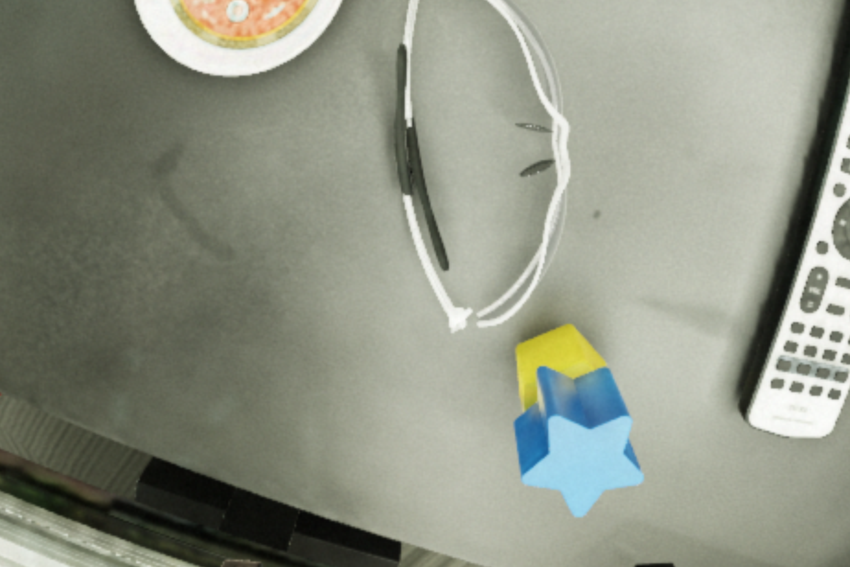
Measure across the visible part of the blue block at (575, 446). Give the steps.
Real size ≈ 5.2 cm
Endpoints: (560, 371), (588, 508)
Apparent size = √((588 − 560)² + (508 − 371)²) = 140 px
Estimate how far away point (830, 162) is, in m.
0.264
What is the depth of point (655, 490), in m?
0.345
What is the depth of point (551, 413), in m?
0.241
